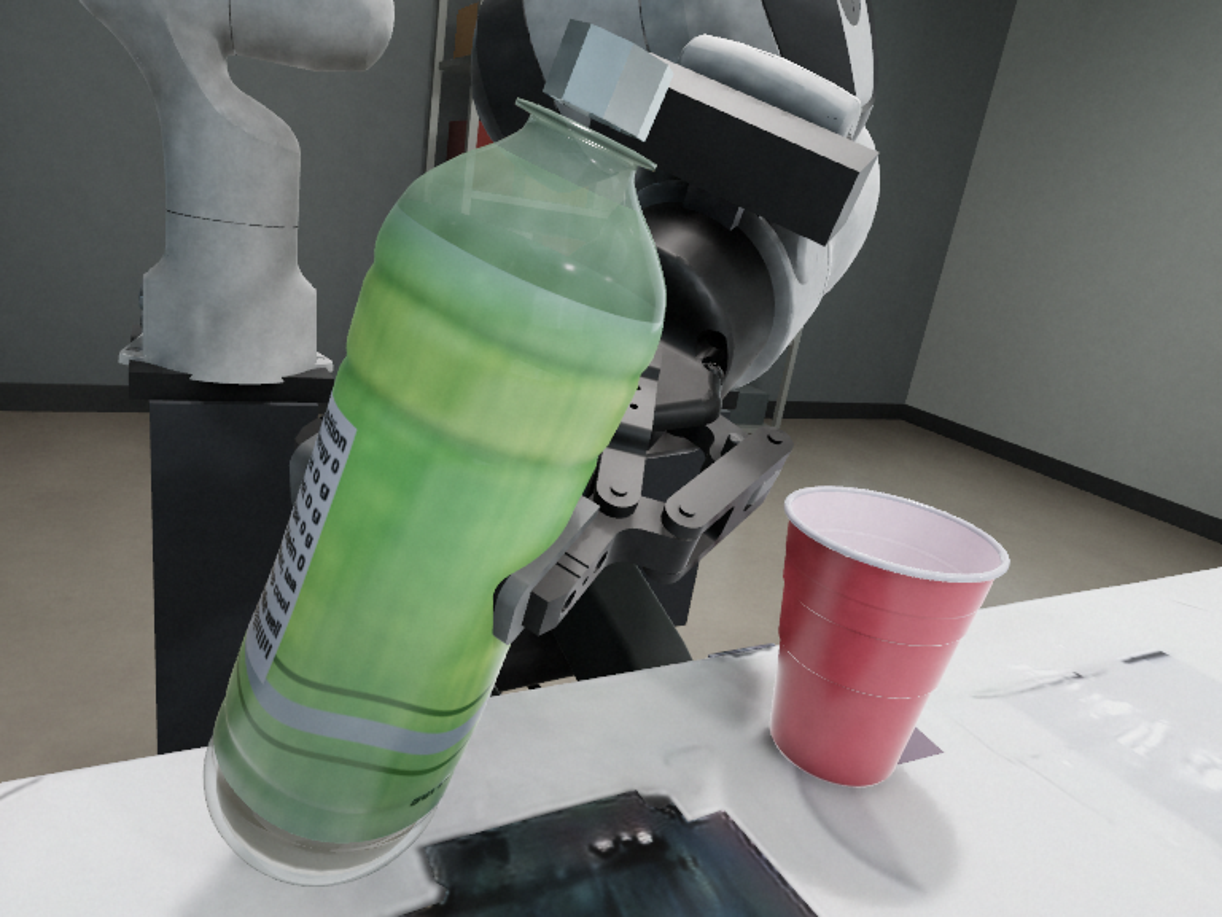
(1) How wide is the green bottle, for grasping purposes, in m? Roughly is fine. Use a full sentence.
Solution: The green bottle is approximately 0.06 metres in width.
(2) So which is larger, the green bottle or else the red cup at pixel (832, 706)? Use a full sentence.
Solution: Between the green bottle and the red cup at pixel (832, 706), the physically larger object is the green bottle.
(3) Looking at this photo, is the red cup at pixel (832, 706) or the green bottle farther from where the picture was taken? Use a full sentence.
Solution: For the red cup at pixel (832, 706) versus the green bottle, the deeper object is the red cup.
